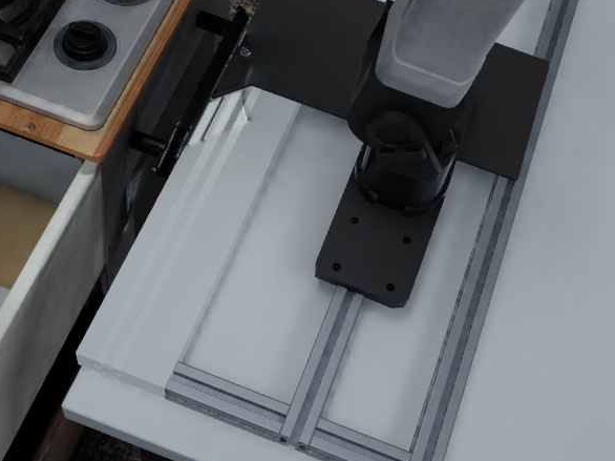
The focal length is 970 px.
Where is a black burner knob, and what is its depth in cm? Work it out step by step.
Pixel: (77, 38)
Edge pixels: (62, 42), (108, 42)
Apparent span = 108 - 62 = 46 px
Physical span ≈ 3.5 cm
Distance from the camera = focal length × physical span / apparent span = 970 × 3.5 / 46 = 73.8 cm
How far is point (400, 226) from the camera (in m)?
0.699
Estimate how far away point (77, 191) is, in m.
0.740
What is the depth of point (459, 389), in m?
0.654
